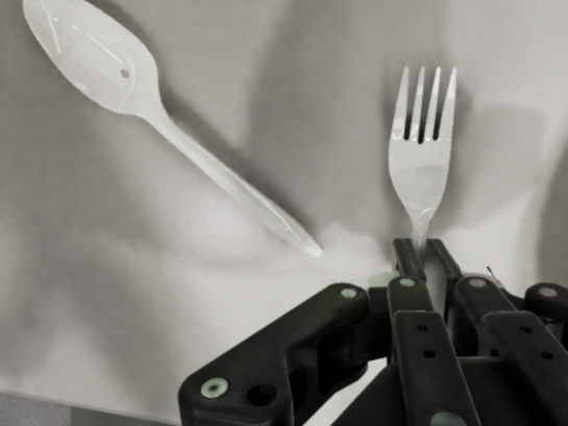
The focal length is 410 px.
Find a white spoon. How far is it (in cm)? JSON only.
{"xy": [98, 50], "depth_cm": 15.4}
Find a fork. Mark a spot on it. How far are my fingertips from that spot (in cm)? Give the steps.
Where the fingertips would meet: pixel (415, 260), depth ≈ 16.9 cm
Fork: pixel (422, 193), depth ≈ 15.9 cm
Forward = object depth - fingertip depth = 15.9 - 16.9 = -1.0 cm
Right of the fingertips ≈ 0.1 cm
Down from the fingertips ≈ -2.8 cm
Straight-line distance = √(forward² + right² + down²) = √((-1.0)² + 0.1² + (-2.8)²) = 3.0 cm
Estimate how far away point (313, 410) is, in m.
0.11
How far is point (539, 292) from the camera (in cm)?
11.8
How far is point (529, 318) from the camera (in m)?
0.10
